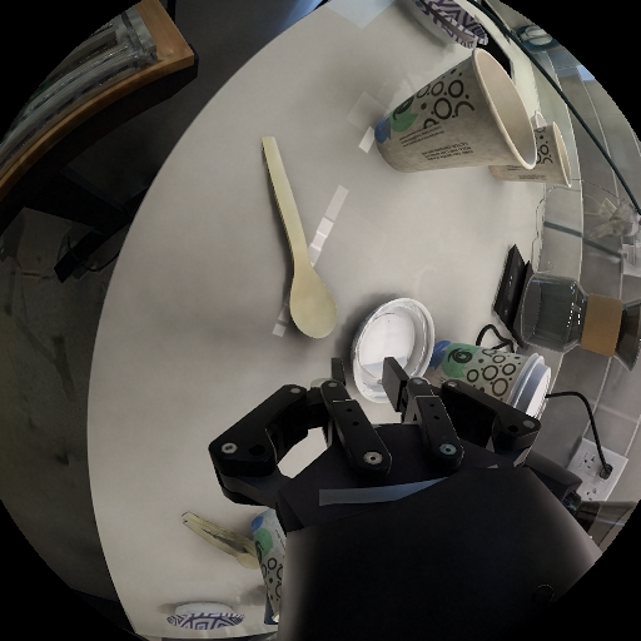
Prompt: what correction lines the end effector up with the black scale at pixel 512,313? horizontal and vertical
(Unit: centimeters) Just the number. Use signs: + is right and down.
Response: +27.4, -0.9

Prompt: How much approach distance remains between the fingertips and the black scale at pixel 512,313? (Unit: centimeters) Just the number.
Response: 15.4

Prompt: Relative to the gripper's current aim, how far over and up or down is the glass coffee carafe at pixel 545,316? (Unit: centimeters) Just the number. Count right and down as positive.
Response: +30.9, -1.5

Prompt: Please estimate how far pixel 605,312 lies ahead of the gripper tips along its pointing axis. (Unit: centimeters) Just the number.
Response: 3.2

Prompt: Distance of the cream utensil at pixel 309,308 from the gripper fingertips? (Unit: centimeters) Just the number.
Response: 5.7

Prompt: Right or left: which way to slide the gripper toward pixel 297,276?
Response: left

Prompt: Up or down, and how much, to bring the fingers in line with pixel 297,276 in the wrist camera picture? (Unit: centimeters) Just the number. Positive means down.
Response: -6.3

